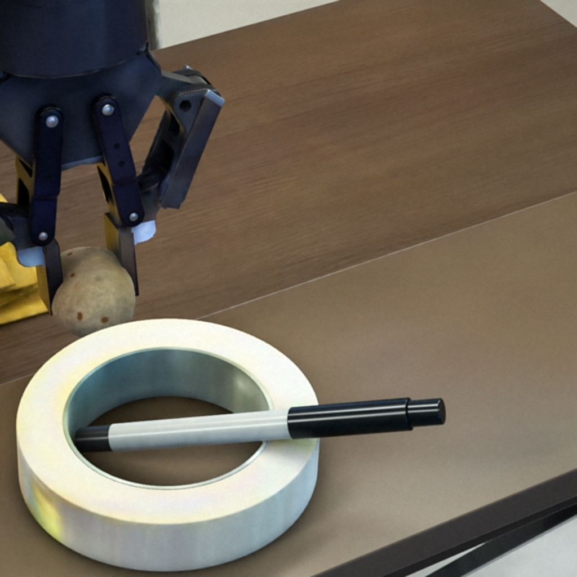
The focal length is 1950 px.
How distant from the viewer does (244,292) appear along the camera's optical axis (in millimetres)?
1033

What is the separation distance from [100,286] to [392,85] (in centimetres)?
37.7

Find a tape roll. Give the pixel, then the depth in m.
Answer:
(126,512), 0.683 m

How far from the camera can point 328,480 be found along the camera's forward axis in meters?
0.734

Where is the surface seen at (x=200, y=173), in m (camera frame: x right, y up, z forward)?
(-0.051, 0.066, 1.121)

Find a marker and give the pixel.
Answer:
(93, 441)

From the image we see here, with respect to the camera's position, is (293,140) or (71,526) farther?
(293,140)

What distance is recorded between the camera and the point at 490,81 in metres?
1.209

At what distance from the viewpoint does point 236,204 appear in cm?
109.7

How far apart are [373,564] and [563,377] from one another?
0.418 feet

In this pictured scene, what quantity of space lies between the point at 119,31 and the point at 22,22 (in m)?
0.041

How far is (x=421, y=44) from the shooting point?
1242 mm

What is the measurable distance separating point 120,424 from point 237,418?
0.155ft

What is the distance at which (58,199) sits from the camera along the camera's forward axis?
1.097 metres

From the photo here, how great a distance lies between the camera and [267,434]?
707 mm

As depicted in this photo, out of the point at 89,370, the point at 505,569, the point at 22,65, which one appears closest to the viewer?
the point at 89,370

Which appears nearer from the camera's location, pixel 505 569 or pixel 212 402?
pixel 212 402

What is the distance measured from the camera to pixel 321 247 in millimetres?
1067

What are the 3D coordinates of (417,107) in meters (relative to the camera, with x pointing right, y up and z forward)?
(0.079, 0.110, 1.183)
